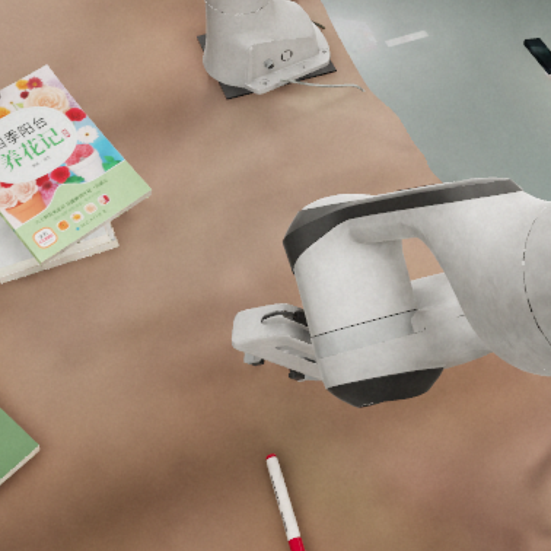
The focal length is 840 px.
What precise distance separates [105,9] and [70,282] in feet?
1.995

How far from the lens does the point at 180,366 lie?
46.02 inches

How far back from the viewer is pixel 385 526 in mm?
1031

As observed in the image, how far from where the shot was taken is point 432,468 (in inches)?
42.10

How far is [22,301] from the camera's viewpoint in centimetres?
123.9

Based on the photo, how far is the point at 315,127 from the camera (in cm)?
141.3

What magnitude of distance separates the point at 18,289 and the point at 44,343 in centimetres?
10.3

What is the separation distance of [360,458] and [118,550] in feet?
1.018

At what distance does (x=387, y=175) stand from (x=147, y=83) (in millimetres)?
453

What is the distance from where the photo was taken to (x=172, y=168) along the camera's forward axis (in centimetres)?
137.1

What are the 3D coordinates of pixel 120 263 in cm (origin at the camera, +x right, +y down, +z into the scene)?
(-22.4, -1.9, 127.0)

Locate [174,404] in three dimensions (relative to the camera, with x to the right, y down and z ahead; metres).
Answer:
(-0.131, 0.170, 1.137)

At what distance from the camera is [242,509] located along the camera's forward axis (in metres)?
1.053

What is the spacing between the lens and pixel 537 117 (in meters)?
2.429

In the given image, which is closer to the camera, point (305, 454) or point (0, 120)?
point (305, 454)

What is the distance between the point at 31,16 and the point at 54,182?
1.856 feet

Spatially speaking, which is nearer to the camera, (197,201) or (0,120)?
(0,120)

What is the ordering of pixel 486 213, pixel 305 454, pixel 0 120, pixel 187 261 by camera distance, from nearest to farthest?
pixel 486 213
pixel 305 454
pixel 0 120
pixel 187 261

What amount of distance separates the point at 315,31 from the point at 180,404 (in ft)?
2.479

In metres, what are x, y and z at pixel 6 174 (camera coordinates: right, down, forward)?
(-0.352, -0.135, 1.162)

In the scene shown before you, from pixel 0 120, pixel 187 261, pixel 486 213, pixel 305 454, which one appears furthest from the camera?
pixel 187 261

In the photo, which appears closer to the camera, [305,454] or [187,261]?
[305,454]

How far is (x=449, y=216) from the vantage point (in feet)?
1.798
